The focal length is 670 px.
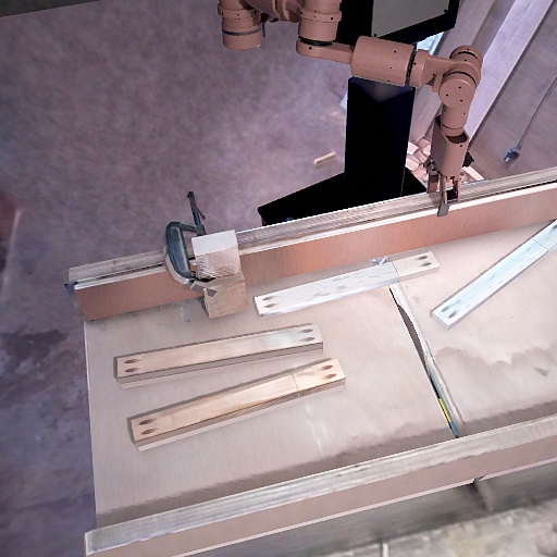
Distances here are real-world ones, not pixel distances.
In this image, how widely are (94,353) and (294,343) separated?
0.40m

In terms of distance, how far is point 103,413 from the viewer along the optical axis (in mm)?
1236

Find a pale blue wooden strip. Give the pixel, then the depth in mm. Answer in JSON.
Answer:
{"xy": [474, 293], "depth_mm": 1338}

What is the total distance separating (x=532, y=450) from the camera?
1.09 metres

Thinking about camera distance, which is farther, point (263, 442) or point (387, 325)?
point (387, 325)

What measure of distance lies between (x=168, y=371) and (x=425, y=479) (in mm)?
498

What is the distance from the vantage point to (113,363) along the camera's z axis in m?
1.30

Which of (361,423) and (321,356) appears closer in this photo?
(361,423)

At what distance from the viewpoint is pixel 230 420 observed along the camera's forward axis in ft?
3.94

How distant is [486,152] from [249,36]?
1.70m

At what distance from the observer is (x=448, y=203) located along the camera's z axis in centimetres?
134.0

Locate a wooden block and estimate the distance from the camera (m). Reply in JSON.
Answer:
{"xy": [221, 271], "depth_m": 1.277}

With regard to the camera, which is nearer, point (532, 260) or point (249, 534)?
point (249, 534)

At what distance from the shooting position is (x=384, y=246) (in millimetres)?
1412

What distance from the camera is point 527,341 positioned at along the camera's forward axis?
1.29 meters

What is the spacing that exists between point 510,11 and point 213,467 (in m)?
2.21

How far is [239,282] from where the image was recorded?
1.29 meters

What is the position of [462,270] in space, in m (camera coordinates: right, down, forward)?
(0.386, -0.017, 1.403)

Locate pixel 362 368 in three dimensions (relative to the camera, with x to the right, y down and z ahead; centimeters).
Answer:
(16.0, 17.0, 126.8)
